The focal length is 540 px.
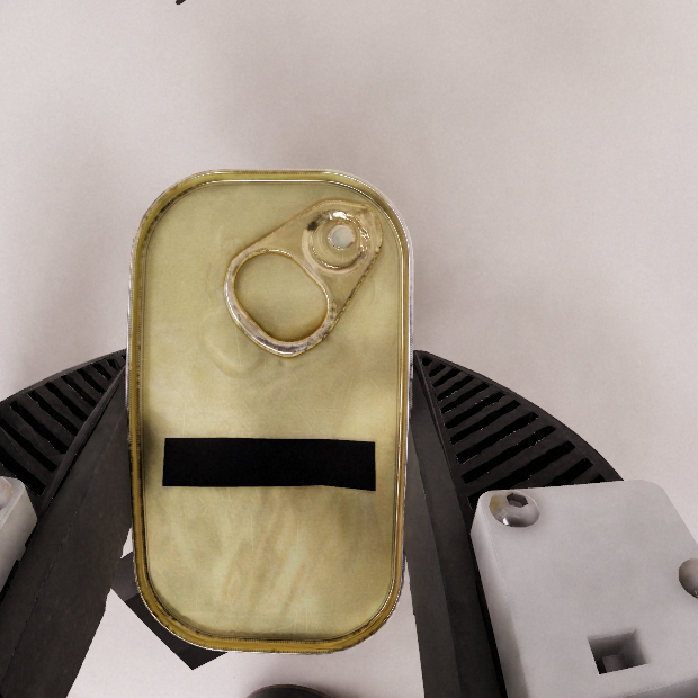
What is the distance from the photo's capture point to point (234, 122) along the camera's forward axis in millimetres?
211

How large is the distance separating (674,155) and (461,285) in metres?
0.125

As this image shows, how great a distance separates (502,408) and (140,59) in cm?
21.4

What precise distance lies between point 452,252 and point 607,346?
0.268 ft

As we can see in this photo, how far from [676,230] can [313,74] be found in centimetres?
17.7

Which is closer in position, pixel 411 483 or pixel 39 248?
pixel 411 483

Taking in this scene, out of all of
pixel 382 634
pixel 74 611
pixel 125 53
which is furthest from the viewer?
pixel 382 634

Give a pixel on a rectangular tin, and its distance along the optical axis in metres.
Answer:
(241, 439), 0.103 metres

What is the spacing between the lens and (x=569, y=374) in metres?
0.223

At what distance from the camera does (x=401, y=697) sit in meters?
0.243

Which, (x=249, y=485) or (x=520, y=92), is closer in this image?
(x=249, y=485)

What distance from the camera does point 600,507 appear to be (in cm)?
6.8

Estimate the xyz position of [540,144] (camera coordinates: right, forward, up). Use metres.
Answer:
(0.083, 0.211, 0.087)

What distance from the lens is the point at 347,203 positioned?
0.104 metres

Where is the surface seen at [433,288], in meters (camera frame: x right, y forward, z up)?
(0.035, 0.219, 0.025)

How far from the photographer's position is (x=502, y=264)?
0.713ft

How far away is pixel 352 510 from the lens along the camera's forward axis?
10.5 centimetres

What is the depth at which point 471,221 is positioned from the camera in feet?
0.707
